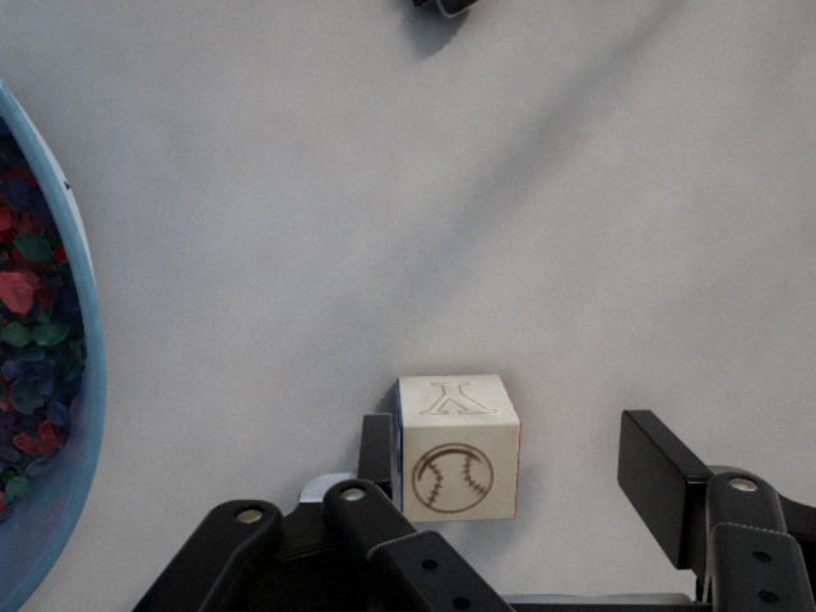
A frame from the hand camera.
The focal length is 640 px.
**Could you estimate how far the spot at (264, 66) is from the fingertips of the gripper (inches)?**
4.5 inches

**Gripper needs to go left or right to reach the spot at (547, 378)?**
right

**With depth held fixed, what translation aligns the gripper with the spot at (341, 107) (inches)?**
1.7 inches to the left, 3.4 inches up

